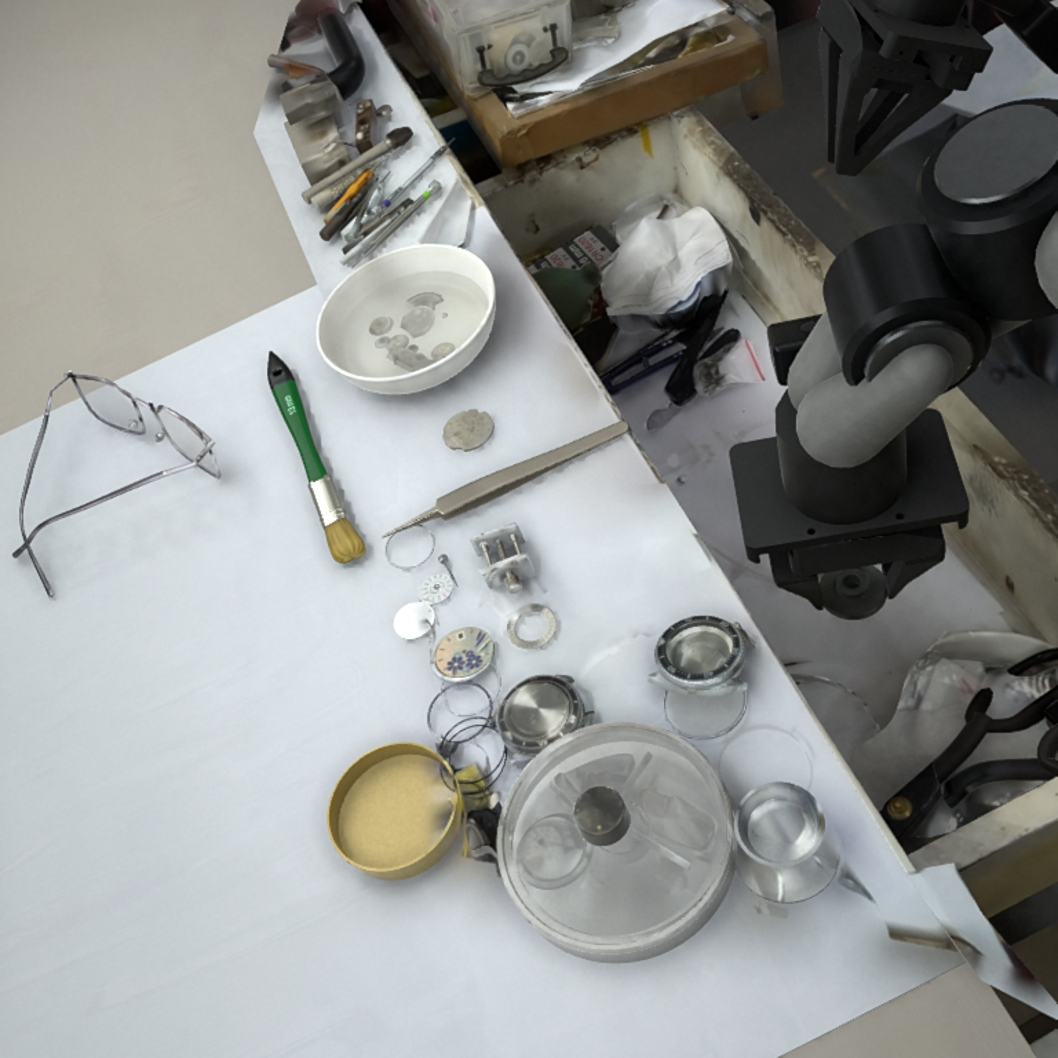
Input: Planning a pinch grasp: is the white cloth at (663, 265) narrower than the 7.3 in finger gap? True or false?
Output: true
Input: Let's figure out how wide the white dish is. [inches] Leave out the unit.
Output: 4.1
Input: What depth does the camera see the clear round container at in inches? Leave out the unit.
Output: 18.3
